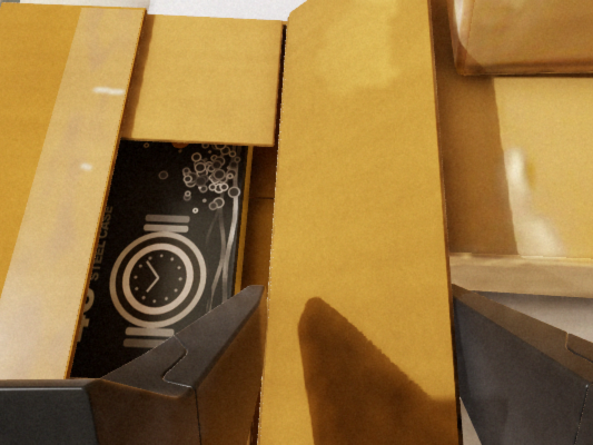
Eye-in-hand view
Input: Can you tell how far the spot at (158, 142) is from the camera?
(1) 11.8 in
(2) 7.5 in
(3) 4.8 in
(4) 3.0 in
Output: 2
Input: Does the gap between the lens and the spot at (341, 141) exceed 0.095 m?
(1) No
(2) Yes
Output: 2
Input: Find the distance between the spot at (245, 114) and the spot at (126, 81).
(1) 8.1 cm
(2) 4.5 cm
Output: 2
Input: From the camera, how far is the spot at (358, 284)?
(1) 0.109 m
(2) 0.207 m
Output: 1
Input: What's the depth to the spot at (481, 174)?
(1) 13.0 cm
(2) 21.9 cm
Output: 1
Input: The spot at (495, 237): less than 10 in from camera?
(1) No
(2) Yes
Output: 2
